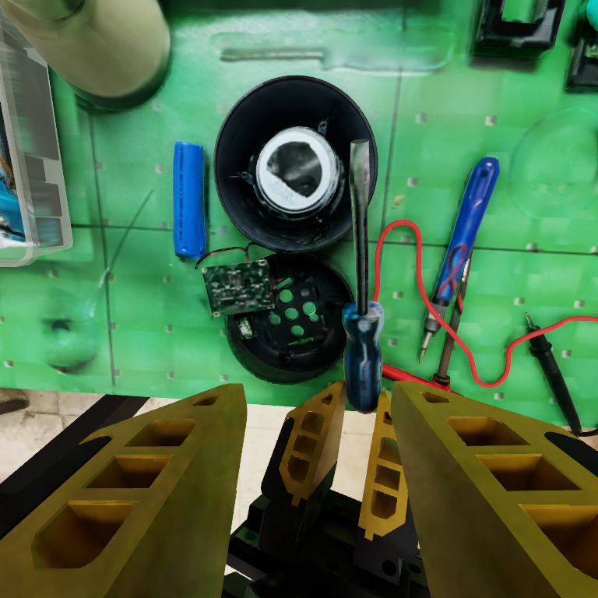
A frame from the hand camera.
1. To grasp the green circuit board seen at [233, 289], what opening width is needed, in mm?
That'd be about 47 millimetres.
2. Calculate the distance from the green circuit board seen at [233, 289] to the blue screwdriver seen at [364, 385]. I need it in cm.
11.4 centimetres or so.
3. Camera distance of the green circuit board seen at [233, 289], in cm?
Looks like 22.1 centimetres.
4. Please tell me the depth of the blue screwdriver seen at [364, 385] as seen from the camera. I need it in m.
The depth is 0.160 metres.
